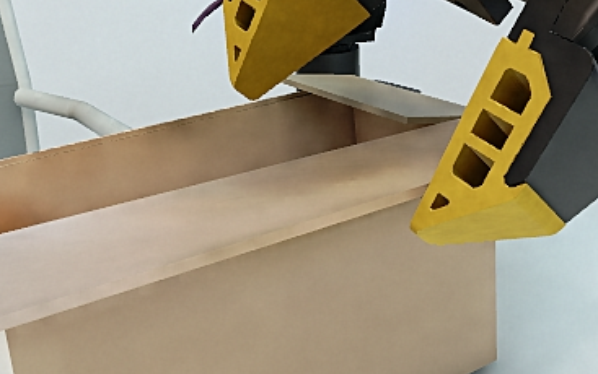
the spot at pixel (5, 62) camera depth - 1140 mm
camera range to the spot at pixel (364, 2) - 310 mm
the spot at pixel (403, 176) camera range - 248 mm
